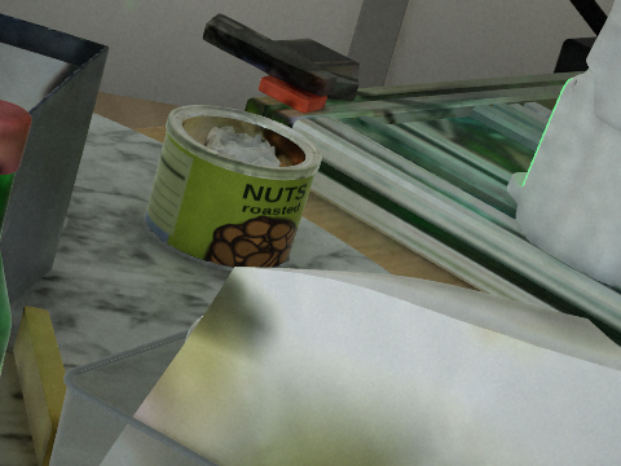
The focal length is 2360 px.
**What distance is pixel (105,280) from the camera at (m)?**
Around 1.20 m.

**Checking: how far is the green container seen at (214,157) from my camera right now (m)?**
Around 1.23 m.

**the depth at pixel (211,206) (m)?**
Around 1.24 m.

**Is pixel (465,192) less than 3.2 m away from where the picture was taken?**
Yes.

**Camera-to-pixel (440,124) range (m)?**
Around 1.58 m.

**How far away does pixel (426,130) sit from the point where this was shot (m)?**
Around 1.56 m.

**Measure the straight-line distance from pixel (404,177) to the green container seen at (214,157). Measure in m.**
Around 0.23 m.

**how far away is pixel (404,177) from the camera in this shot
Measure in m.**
Around 1.44 m.

